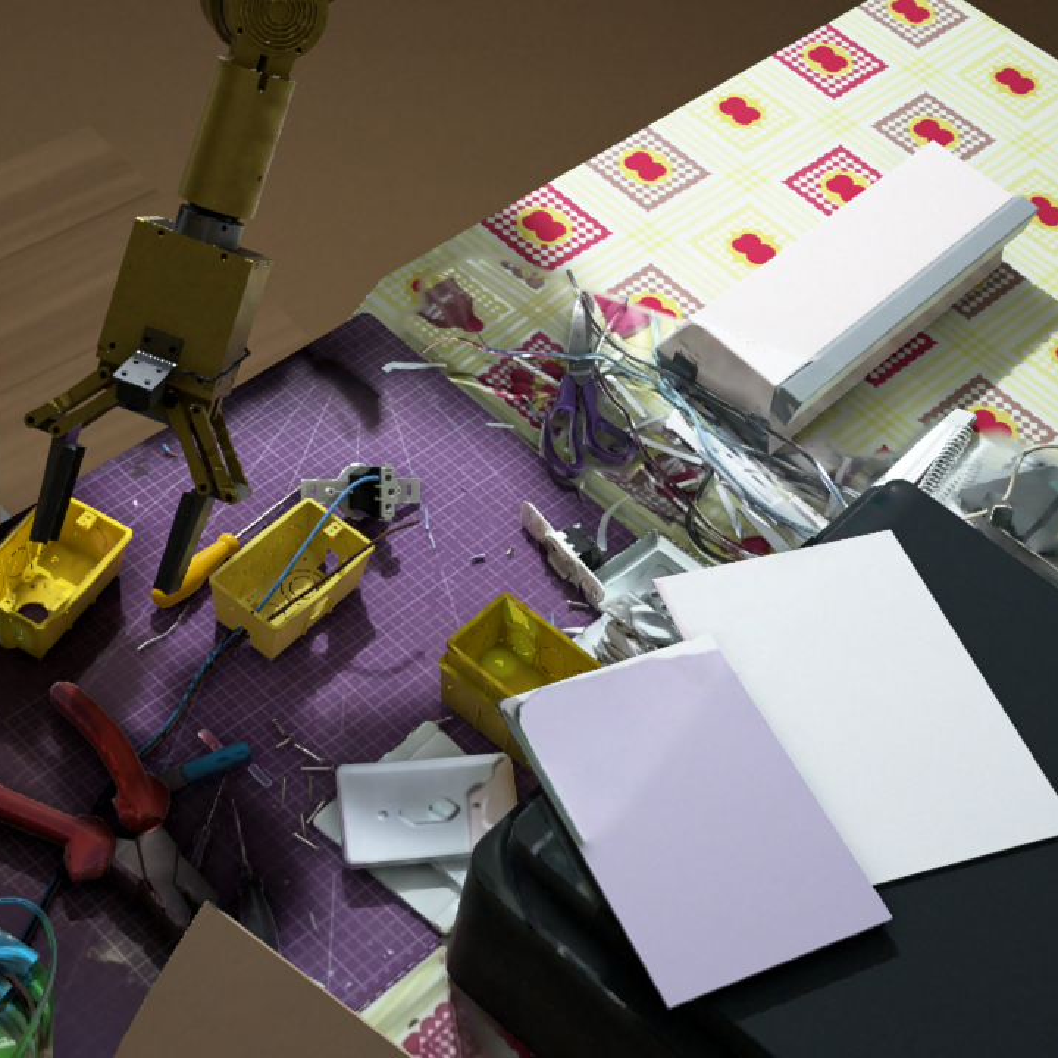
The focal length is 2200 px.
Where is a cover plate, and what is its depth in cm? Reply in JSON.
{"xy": [396, 830], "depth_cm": 141.0}
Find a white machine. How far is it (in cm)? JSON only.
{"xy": [810, 341], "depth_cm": 168.1}
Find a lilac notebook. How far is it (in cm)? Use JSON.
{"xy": [722, 861], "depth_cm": 126.3}
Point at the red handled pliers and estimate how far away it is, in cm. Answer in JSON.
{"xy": [144, 805], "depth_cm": 138.2}
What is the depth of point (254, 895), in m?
1.367
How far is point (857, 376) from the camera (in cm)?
175.0
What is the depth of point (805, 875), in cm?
126.6
